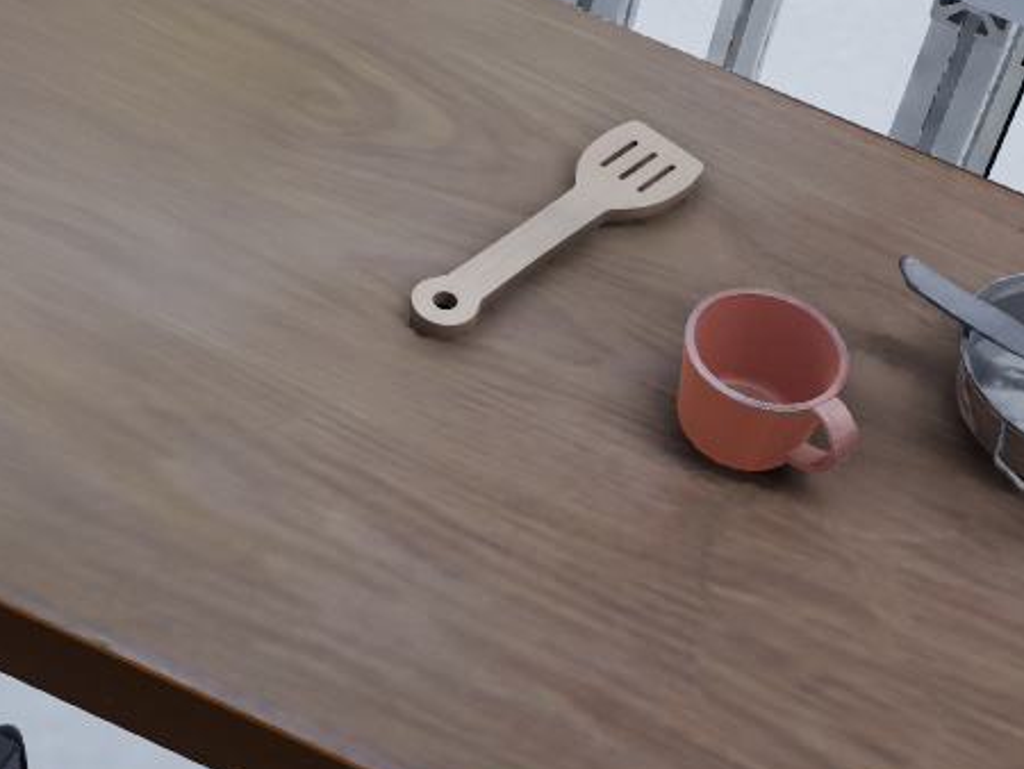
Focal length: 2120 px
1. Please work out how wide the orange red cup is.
5.8 cm
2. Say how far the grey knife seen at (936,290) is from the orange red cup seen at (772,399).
7.4 cm
